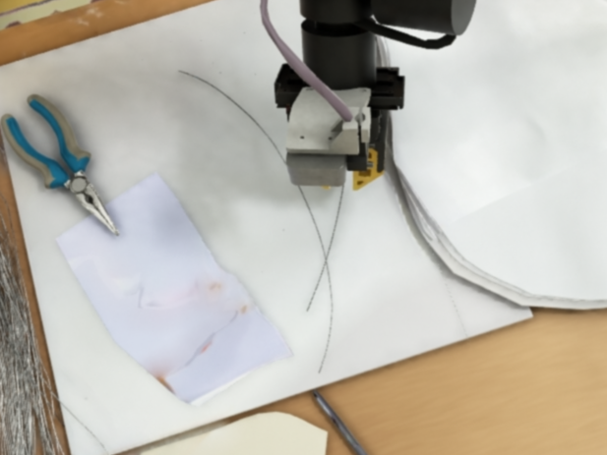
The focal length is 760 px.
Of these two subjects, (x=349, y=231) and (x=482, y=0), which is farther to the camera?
(x=482, y=0)

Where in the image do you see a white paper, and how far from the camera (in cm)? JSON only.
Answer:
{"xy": [153, 258], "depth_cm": 67.7}

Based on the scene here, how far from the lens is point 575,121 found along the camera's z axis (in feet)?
2.199

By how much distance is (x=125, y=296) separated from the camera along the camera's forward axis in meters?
0.670

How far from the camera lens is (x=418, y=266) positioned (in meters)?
0.655

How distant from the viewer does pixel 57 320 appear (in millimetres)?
671

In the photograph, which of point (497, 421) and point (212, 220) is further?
point (212, 220)

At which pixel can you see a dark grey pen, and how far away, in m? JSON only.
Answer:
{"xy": [345, 429], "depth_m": 0.621}

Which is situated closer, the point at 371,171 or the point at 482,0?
the point at 371,171

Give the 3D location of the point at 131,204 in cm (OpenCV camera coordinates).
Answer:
(-15.7, -2.1, 69.5)

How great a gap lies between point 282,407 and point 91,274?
8.13 inches

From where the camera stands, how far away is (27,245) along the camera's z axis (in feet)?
2.280

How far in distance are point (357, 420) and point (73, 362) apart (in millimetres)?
248

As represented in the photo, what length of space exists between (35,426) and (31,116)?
0.290 meters

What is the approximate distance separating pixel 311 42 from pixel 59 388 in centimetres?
36.1

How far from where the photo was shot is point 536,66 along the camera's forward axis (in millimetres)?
689

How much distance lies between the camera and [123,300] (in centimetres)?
66.9

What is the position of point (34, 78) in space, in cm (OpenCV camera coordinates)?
(-26.4, -14.7, 74.6)

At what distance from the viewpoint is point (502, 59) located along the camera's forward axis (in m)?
0.694
